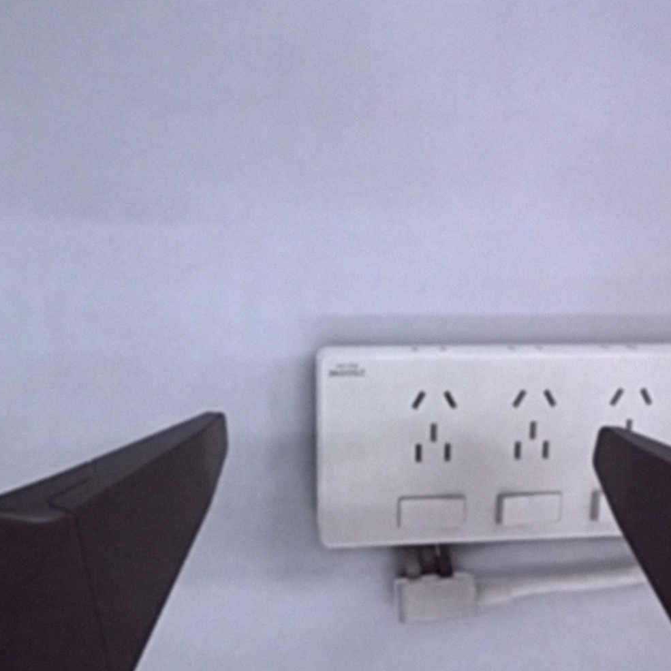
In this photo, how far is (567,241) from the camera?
222mm

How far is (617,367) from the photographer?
7.93 inches

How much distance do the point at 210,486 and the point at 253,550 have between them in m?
0.144

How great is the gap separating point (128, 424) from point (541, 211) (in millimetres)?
210

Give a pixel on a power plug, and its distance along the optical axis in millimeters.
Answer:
(426, 592), 199 millimeters

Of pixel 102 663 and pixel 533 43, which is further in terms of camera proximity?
pixel 533 43

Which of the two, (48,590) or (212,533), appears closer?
(48,590)

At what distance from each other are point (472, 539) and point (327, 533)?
6.4cm

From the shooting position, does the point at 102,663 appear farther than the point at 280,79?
No

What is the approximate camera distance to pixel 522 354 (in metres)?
0.199

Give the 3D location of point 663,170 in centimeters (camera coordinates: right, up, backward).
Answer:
(15.1, 7.5, -22.1)

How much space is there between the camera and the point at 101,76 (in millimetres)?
208

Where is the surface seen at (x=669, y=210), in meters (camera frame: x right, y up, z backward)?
(0.156, 0.058, -0.223)

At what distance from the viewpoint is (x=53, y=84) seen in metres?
0.207

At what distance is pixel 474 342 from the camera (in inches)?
8.80

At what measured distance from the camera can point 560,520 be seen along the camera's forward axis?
206 millimetres

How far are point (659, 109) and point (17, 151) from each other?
0.277m

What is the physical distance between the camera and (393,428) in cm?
19.9
